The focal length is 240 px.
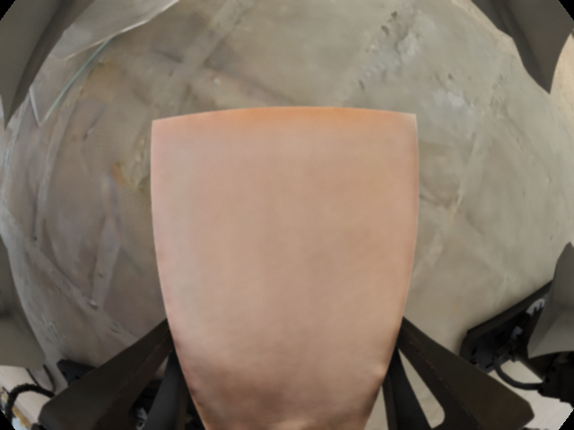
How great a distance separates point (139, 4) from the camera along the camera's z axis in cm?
6.2

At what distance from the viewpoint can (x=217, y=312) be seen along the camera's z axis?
0.07m

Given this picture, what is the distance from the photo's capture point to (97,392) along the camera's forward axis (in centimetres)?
3.5

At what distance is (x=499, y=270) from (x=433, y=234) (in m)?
0.09

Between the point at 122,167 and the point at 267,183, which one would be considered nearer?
the point at 267,183

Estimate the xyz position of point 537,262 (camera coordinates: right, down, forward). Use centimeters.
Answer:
(26.4, 5.0, 14.8)

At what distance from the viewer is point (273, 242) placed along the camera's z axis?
2.56 inches

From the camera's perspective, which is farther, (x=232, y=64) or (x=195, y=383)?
(x=232, y=64)

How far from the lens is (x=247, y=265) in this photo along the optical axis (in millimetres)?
66

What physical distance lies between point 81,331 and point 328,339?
0.25m

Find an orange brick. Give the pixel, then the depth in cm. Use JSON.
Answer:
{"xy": [320, 316], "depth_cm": 6.8}

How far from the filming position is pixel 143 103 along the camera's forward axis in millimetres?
135

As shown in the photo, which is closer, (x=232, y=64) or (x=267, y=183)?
(x=267, y=183)

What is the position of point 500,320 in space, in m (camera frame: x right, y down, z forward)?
(0.197, 0.097, 0.142)

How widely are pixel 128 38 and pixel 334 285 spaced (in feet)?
0.74

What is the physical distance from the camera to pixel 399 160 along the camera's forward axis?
0.206ft

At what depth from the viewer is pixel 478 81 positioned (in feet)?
0.42
